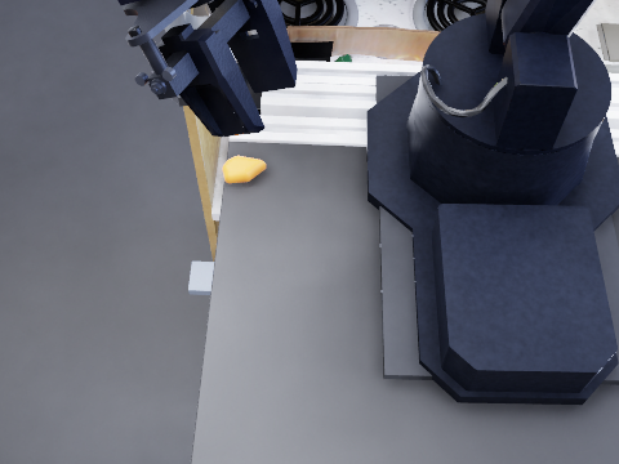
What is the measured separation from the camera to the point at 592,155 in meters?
0.47

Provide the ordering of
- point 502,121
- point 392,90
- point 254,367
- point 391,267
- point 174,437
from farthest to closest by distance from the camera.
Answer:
1. point 174,437
2. point 392,90
3. point 391,267
4. point 254,367
5. point 502,121

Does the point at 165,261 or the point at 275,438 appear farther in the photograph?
the point at 165,261

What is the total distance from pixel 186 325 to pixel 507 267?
3.412ft

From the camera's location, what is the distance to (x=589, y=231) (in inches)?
15.86

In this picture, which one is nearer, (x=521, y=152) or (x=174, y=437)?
(x=521, y=152)

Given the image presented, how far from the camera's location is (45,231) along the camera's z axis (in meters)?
1.47

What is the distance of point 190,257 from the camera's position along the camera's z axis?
1443 millimetres

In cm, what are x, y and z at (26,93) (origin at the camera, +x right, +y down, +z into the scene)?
(-60.9, -29.8, 165.1)

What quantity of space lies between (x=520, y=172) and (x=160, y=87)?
0.20m

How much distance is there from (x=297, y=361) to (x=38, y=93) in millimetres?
1423

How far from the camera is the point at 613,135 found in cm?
48.9

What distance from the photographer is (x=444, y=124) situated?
1.308ft

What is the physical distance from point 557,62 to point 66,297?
1199 mm

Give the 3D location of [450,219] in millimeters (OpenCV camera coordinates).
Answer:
(76, -7, 407)

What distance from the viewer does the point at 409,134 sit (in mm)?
464

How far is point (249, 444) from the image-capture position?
1.251 feet

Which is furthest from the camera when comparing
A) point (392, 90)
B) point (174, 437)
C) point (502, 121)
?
point (174, 437)

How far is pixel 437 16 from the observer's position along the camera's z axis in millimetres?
895

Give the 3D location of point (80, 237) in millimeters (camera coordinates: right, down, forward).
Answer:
(-437, 11, 1462)

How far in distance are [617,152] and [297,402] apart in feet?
0.85

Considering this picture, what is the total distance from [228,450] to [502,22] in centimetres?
25.6

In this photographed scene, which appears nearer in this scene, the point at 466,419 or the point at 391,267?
the point at 466,419
